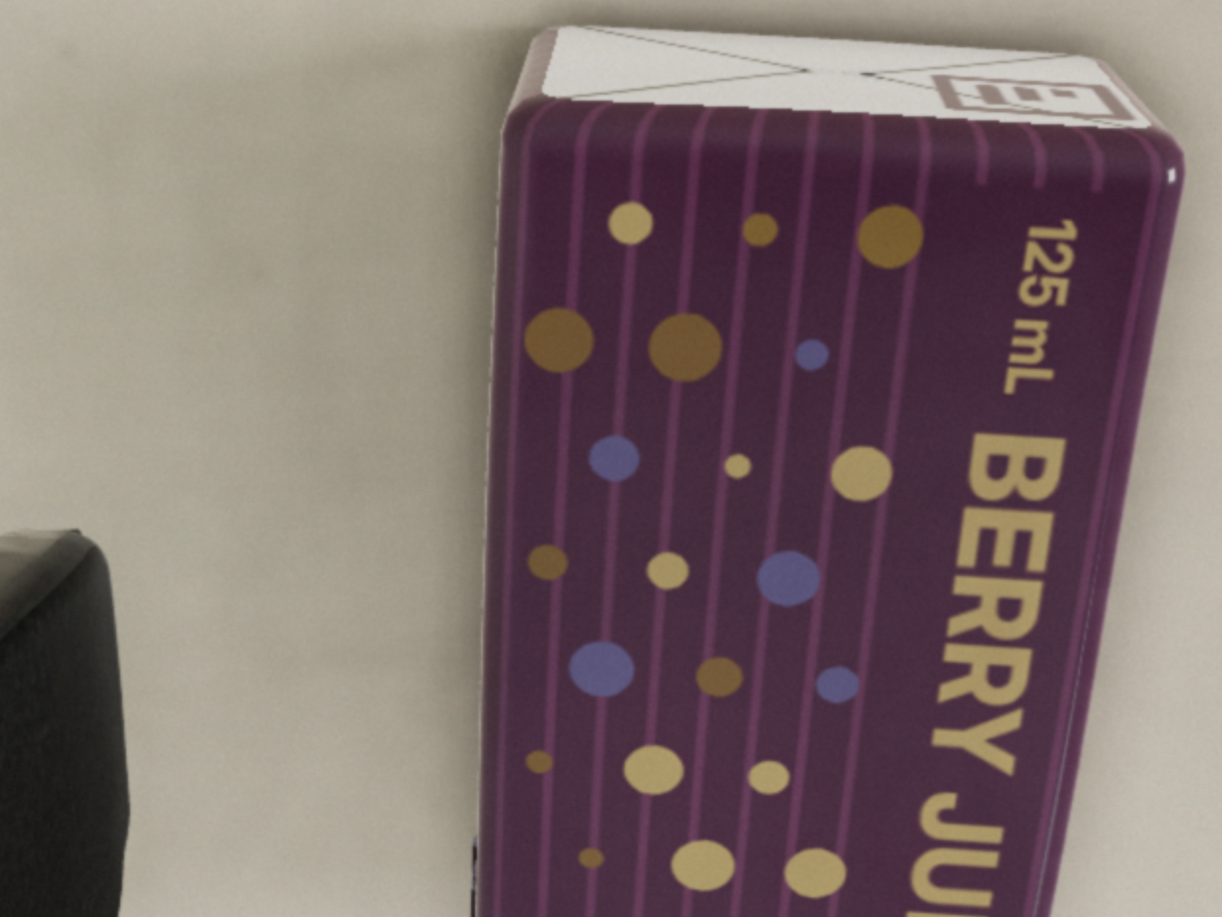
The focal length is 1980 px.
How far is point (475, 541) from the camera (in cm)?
19.2
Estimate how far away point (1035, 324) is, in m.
0.145
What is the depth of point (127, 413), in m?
0.188
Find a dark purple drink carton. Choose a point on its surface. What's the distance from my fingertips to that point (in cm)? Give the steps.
Where the fingertips would meet: pixel (778, 653), depth ≈ 11.8 cm
Dark purple drink carton: pixel (795, 724), depth ≈ 16.1 cm
Ahead = object depth - fingertip depth = 16.1 - 11.8 = 4.3 cm
Right of the fingertips ≈ 0.6 cm
Down from the fingertips ≈ 0.8 cm
Distance = √(ahead² + right² + down²) = √(4.3² + 0.6² + 0.8²) = 4.4 cm
